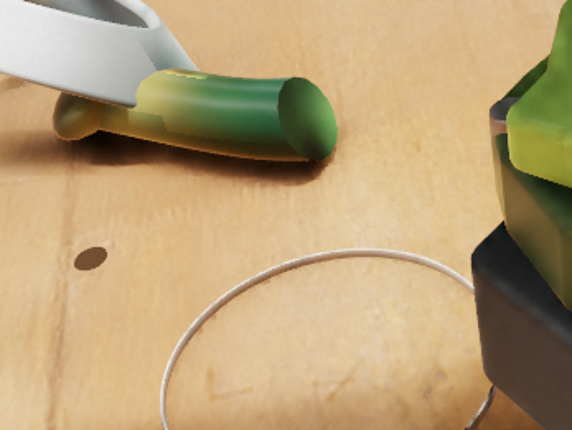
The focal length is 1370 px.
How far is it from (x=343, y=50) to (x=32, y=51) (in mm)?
93

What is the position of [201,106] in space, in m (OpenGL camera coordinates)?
(-0.022, 0.029, -0.367)

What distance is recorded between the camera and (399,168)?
361 millimetres

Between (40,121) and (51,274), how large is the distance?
0.077m

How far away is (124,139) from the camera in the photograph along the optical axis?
1.325ft

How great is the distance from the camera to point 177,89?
0.373m

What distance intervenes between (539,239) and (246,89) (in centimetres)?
16.5

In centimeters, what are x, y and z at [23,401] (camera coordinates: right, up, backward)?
(-6.3, -4.5, -32.6)

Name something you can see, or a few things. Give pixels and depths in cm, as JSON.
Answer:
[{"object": "thin whitish ring", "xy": [251, 284], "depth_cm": 33.7}]

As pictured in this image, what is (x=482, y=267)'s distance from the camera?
22.4 centimetres

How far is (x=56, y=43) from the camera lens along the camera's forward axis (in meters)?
0.380

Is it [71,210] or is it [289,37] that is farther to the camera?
[289,37]

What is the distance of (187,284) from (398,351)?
0.209 feet

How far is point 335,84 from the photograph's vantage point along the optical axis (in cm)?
39.9

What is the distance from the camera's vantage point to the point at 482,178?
35.0 centimetres

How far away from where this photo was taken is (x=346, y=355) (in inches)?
12.29
